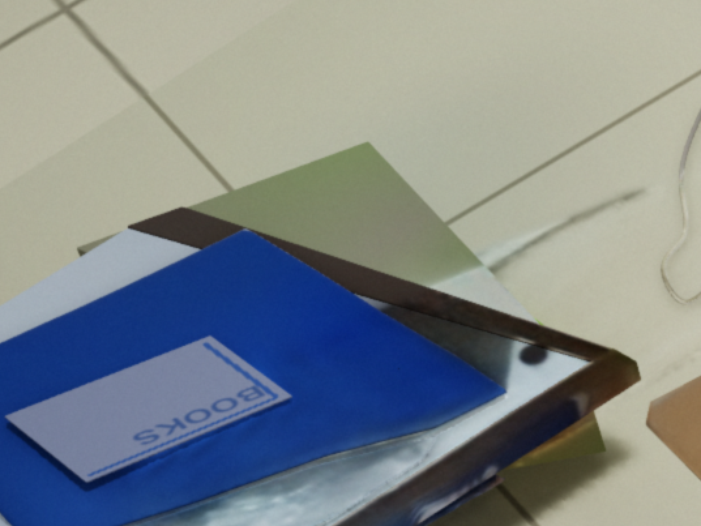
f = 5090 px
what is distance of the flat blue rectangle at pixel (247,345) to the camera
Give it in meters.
3.40 m
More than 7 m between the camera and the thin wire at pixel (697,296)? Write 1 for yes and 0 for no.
0
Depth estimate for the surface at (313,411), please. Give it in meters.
3.35 m
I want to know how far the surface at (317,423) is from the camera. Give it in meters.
3.34 m
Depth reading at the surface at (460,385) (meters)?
3.35 m
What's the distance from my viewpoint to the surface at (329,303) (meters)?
3.42 m
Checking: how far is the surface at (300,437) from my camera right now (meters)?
3.34 m
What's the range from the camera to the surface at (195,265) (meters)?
3.48 m
